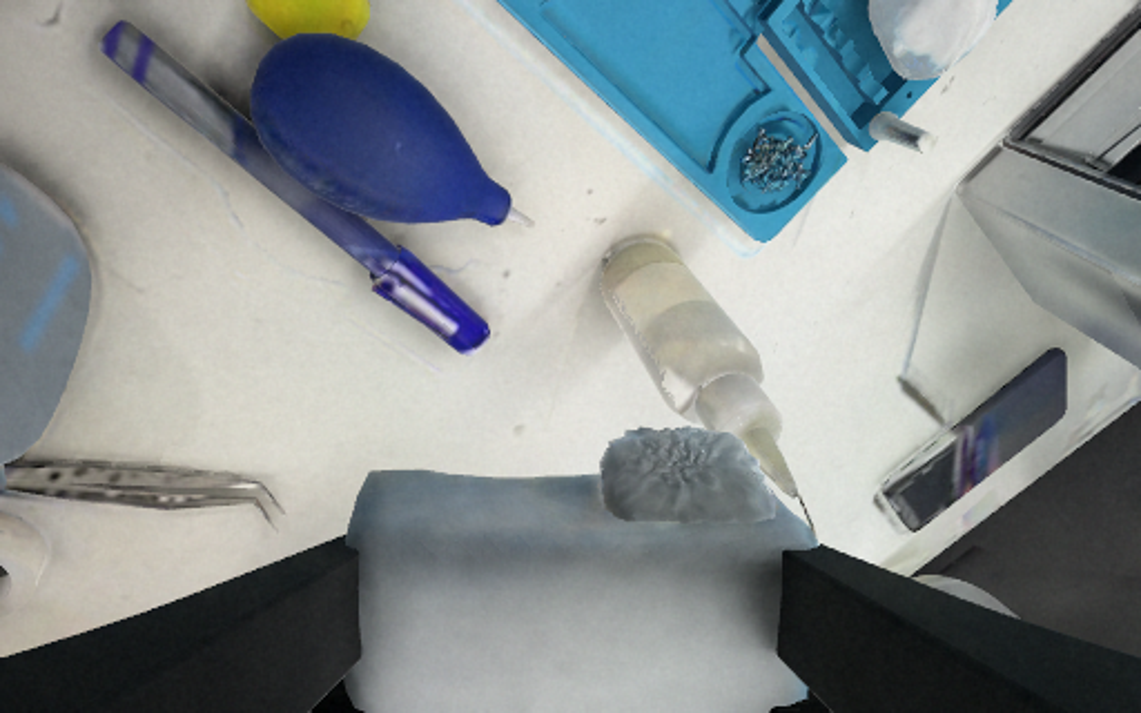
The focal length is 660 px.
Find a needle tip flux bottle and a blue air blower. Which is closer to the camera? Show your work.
Needle tip flux bottle: at (676, 308), depth ≈ 21.3 cm
Blue air blower: at (344, 143), depth ≈ 16.0 cm
Depths: 16.0 < 21.3
Answer: blue air blower
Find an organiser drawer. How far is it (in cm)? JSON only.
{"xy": [1066, 137], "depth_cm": 25.0}
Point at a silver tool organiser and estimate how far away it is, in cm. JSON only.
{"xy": [1050, 215], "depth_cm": 24.4}
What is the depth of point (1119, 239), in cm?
22.4
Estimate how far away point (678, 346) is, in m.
0.202
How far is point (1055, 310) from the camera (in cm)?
32.0
